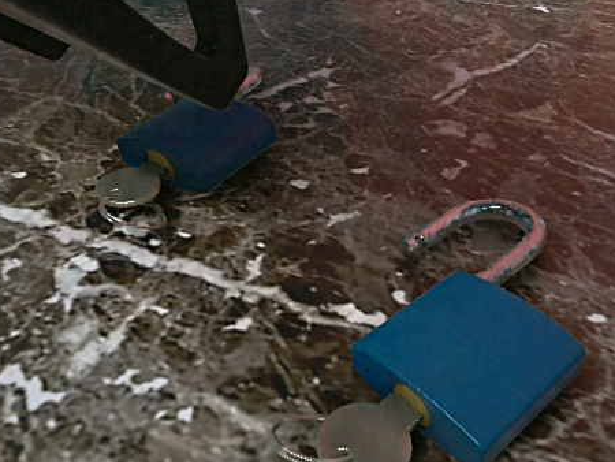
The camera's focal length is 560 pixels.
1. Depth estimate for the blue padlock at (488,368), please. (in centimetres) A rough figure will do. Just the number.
10
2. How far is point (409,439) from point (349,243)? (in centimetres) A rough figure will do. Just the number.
7
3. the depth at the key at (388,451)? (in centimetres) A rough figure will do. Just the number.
10
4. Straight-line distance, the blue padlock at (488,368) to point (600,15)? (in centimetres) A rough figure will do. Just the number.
23
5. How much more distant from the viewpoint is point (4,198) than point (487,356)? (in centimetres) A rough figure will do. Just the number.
9
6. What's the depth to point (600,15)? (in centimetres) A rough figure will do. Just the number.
26
